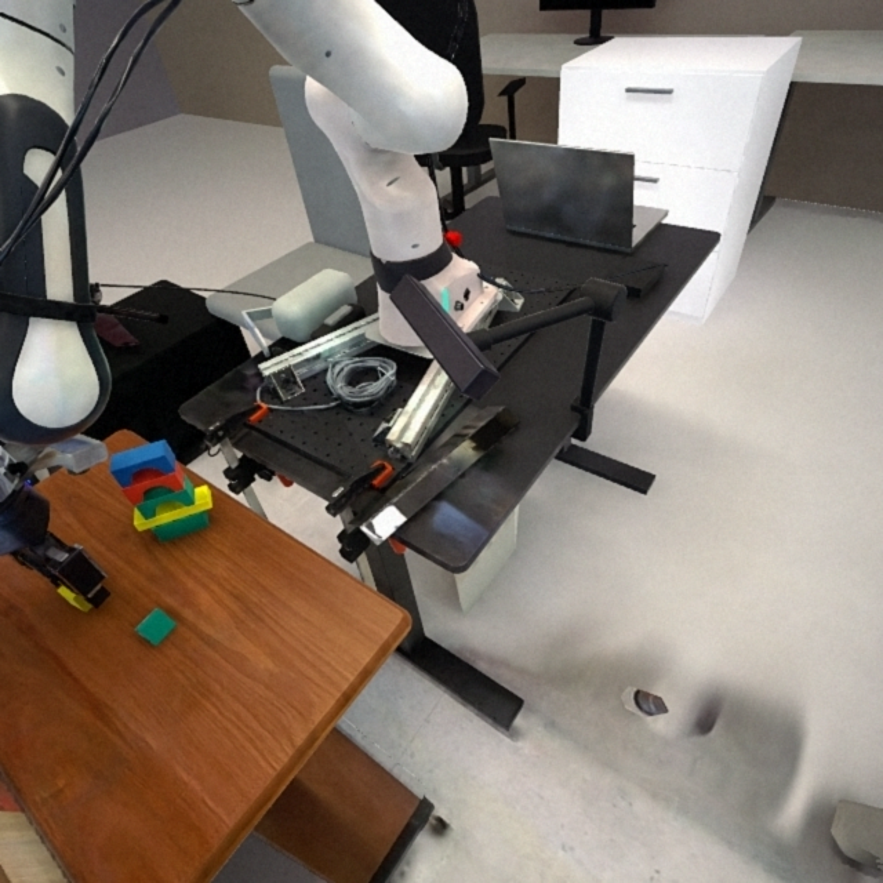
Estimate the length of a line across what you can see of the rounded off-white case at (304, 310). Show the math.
True size ≈ 22.2 cm
Edges: (252, 337), (354, 285)
Apparent size = √((354 - 252)² + (337 - 285)²) = 114 px
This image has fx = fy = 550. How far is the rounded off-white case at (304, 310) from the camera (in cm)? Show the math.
Distance from the camera = focal length × true size / apparent size = 550 × 22.2 / 114 = 107.1 cm
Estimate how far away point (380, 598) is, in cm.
61.7
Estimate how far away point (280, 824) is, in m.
1.07
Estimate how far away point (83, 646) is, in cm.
61.2
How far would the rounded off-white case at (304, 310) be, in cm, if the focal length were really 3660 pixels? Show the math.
Distance from the camera = focal length × true size / apparent size = 3660 × 22.2 / 114 = 712.7 cm
